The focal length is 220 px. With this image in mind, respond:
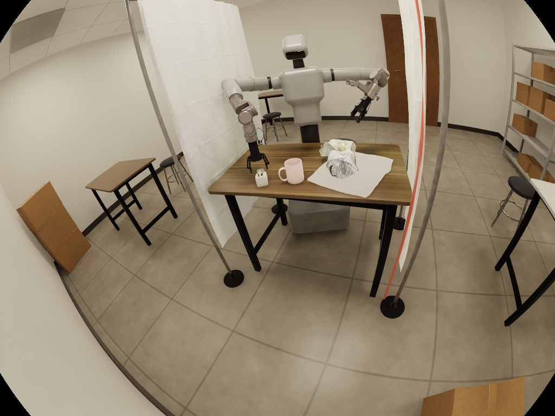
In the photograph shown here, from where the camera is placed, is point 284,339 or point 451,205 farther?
point 451,205

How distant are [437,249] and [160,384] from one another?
7.014ft

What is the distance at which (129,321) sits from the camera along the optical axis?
1333mm

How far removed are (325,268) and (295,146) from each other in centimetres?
85.7

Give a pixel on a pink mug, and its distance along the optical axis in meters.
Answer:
(294, 169), 0.979 meters

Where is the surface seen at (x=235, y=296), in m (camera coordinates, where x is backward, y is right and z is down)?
(-1.440, -0.291, 0.614)

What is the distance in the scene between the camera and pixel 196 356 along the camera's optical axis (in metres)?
1.098

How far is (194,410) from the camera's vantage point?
2.646 feet

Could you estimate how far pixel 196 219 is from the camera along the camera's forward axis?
89.66 inches

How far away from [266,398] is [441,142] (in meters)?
1.358

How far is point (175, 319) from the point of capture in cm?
133.2

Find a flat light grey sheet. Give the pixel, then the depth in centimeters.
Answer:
(356, 183), 93.8 centimeters

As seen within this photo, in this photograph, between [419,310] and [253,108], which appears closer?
[253,108]

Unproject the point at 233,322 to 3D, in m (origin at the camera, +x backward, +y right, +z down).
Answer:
(-1.277, -0.283, 0.734)

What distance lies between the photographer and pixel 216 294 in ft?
4.832

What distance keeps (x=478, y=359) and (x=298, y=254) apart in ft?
4.814

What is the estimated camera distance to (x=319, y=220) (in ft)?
5.422

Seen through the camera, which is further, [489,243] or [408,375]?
[489,243]

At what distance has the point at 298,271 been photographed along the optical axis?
5.008 feet
